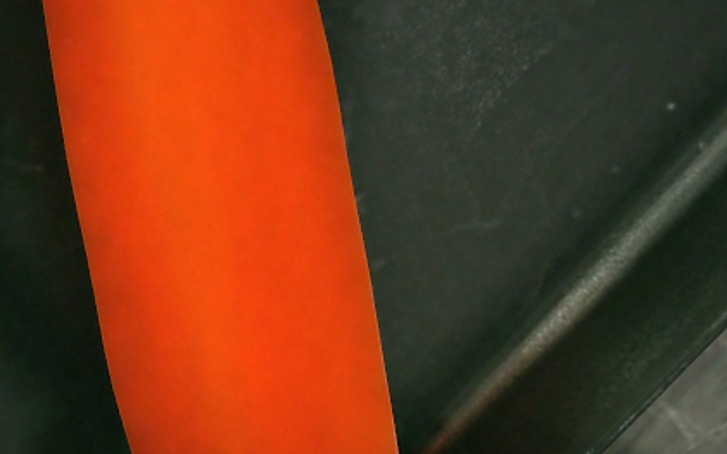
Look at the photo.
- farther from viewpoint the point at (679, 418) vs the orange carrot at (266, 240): The point at (679, 418)
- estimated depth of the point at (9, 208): 17.6 centimeters
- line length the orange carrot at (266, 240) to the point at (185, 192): 1.1 centimeters
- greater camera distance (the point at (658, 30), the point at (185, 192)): The point at (658, 30)
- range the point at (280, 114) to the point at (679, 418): 15.7 centimeters
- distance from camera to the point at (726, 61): 21.5 centimeters
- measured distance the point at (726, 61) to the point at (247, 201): 10.8 centimeters
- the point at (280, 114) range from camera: 14.2 centimeters
